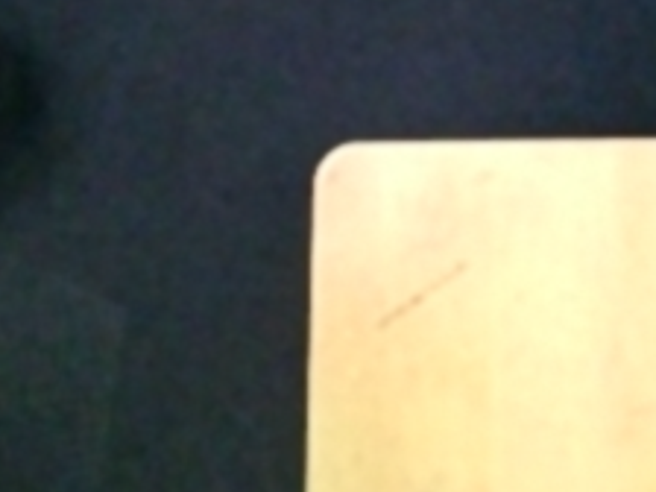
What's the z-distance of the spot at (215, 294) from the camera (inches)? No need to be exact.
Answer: about 13 inches
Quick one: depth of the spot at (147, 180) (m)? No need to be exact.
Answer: about 0.34 metres
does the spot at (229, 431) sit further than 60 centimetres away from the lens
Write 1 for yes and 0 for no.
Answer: 0
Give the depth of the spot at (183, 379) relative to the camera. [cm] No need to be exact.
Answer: about 33 centimetres
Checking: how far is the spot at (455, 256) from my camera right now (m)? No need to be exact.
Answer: about 0.22 metres
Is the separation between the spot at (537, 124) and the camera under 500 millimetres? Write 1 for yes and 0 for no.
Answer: 1
